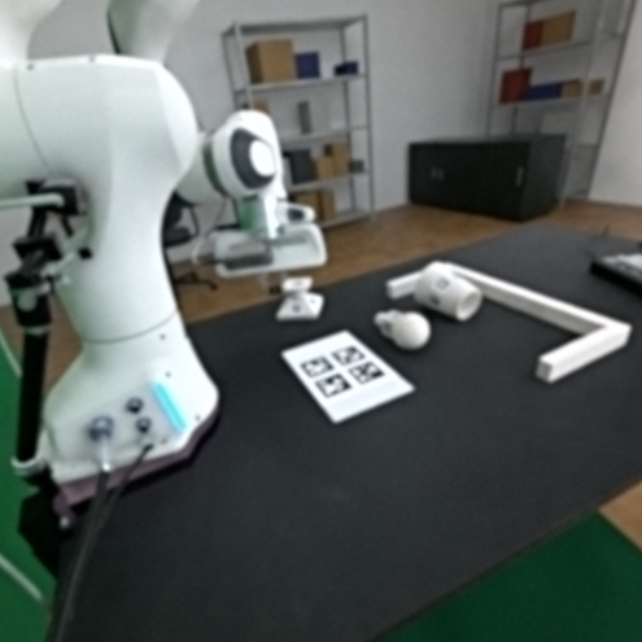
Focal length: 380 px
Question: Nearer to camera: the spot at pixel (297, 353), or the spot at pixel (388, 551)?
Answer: the spot at pixel (388, 551)

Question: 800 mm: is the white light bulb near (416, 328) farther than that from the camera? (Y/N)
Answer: N

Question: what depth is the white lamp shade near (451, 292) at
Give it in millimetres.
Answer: 699 mm

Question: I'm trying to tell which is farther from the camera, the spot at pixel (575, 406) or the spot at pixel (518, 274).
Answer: the spot at pixel (518, 274)

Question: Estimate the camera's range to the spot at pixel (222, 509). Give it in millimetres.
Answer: 405 mm

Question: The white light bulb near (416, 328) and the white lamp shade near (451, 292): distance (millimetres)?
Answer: 133 mm

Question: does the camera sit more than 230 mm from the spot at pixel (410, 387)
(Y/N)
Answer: Y

